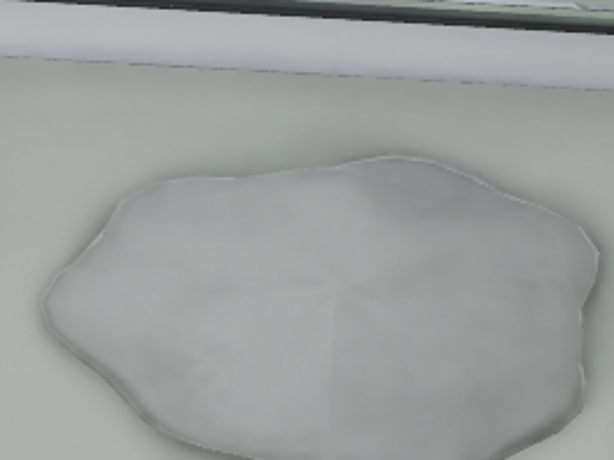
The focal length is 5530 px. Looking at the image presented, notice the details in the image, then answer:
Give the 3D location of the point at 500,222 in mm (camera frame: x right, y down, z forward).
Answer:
(159, -6, 4556)

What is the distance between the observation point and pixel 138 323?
4536 mm

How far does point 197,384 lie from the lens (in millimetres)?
4506

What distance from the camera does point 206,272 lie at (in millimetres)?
4530

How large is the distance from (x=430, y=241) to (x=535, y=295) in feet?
0.317

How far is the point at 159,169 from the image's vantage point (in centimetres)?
463.1

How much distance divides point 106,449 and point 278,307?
190 millimetres

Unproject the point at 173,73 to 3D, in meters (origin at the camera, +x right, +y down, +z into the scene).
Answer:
(-0.112, -0.132, 4.660)

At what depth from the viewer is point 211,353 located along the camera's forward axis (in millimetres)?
4502

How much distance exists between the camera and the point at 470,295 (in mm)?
4509

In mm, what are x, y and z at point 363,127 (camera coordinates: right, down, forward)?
(47, -86, 4640)

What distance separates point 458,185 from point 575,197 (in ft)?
0.329

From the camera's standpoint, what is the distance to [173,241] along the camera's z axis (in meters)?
4.543

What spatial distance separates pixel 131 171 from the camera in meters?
4.631

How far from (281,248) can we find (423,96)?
21.4 centimetres

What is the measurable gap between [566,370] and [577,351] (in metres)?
0.019

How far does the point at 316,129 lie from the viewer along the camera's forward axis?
15.223ft
